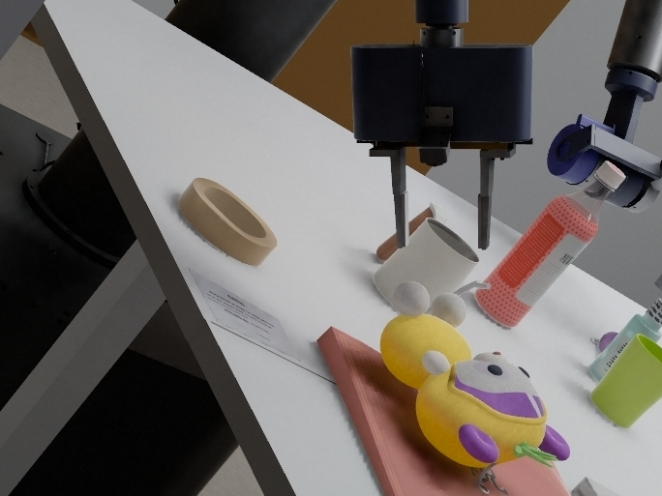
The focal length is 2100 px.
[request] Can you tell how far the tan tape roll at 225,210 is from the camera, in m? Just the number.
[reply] 2.01
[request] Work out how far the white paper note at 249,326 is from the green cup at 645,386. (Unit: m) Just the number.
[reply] 0.70
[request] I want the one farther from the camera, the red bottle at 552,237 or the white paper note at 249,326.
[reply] red bottle
